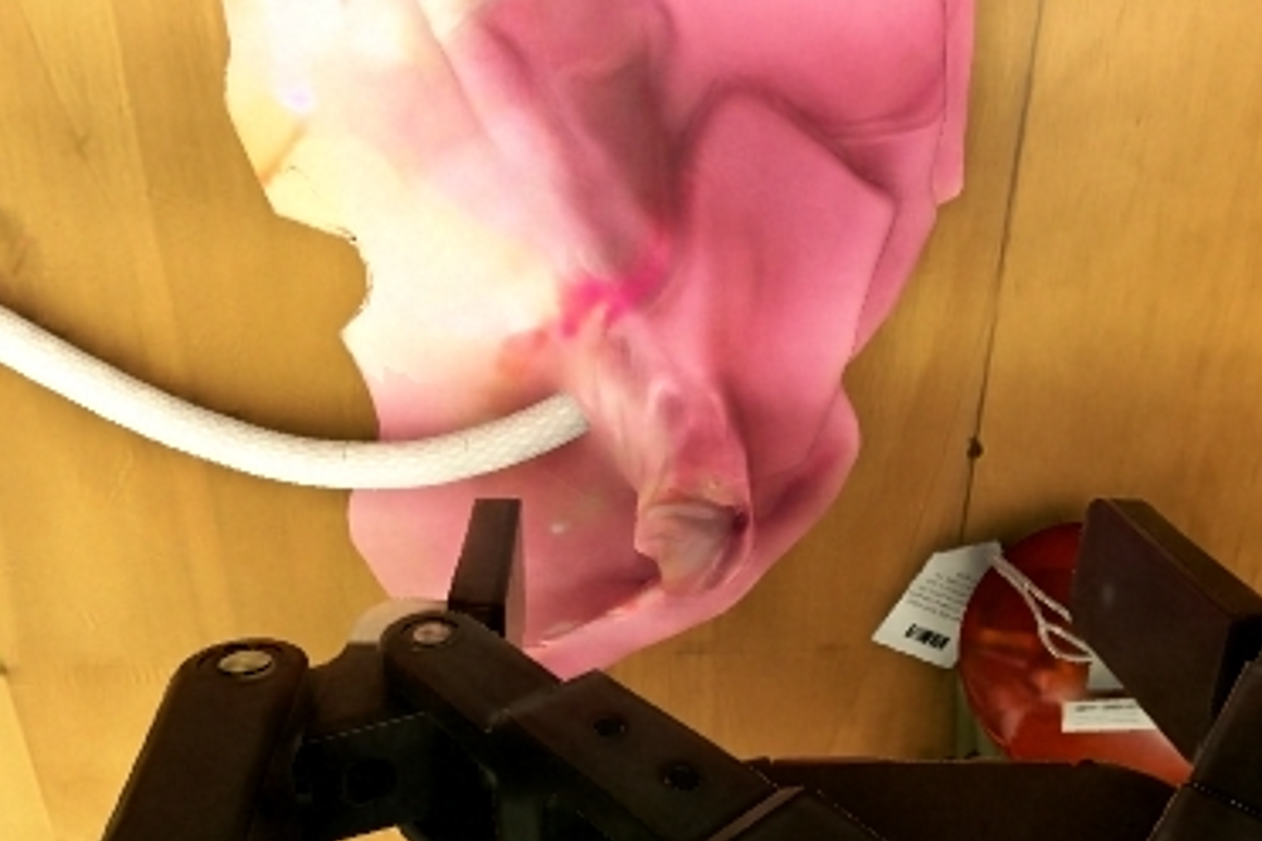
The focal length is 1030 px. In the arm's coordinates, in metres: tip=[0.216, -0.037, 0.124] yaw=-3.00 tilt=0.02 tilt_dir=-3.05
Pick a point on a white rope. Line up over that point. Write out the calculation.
White rope: pixel (28, 340)
Where the gripper would land: (734, 401)
Offset right in the image ≈ -0.181 m
Offset up in the image ≈ -0.001 m
Image right, in the arm's axes = (cos(yaw), sin(yaw)) = (cos(-3.00), sin(-3.00)) = (-0.990, -0.141)
Image up, in the arm's axes = (-sin(yaw), cos(yaw)) = (0.141, -0.990)
Move = offset right × image right + offset up × image up = -0.181 × (-0.990, -0.141) + (-0.001) × (0.141, -0.990) = (0.179, 0.027) m
New position = tip + move = (0.216, -0.037) + (0.179, 0.027) = (0.395, -0.010) m
Distance to move = √(0.179² + 0.027²) = 0.181 m
Lined up before moving (within 0.02 m)? 0.181 ≥ 0.02, so no
